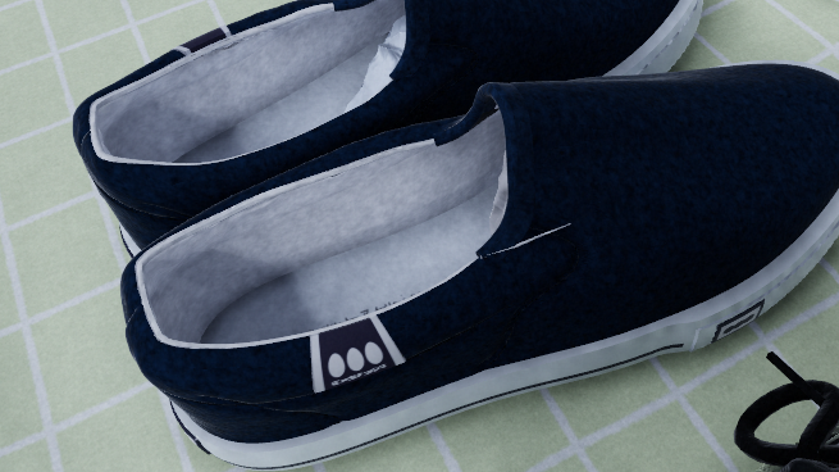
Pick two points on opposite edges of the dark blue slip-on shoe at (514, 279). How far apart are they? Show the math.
Real size ~ 9.3 cm
Opposite edges: (465, 114), (546, 387)
Apparent size = sqrt((546 - 465)**2 + (387 - 114)**2) = 285 px
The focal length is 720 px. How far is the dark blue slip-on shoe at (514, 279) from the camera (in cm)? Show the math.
Distance from the camera = focal length * real size / apparent size = 720 * 9.3 / 285 = 23.5 cm
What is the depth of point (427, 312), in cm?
20.1
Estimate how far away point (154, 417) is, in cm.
25.2
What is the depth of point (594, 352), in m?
0.23
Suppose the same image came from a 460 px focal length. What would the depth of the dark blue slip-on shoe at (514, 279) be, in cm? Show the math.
Distance from the camera = focal length * real size / apparent size = 460 * 9.3 / 285 = 15.0 cm
